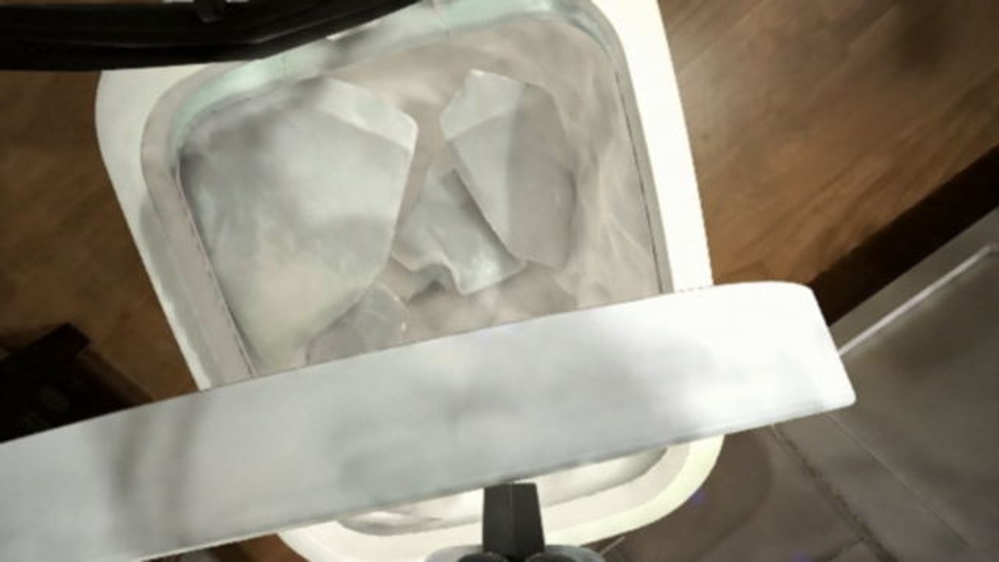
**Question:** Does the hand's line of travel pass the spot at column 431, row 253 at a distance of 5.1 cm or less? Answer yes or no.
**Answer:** No.

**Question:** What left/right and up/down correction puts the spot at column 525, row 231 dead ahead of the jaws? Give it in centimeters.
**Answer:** right 2.1, then up 8.9

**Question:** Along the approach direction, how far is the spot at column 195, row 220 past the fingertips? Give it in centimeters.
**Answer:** 19.5

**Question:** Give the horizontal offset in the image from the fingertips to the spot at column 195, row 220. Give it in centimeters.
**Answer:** left 18.7

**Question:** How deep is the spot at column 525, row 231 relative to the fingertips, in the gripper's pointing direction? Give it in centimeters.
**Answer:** 36.8

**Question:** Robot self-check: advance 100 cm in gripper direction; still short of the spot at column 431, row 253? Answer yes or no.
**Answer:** No.

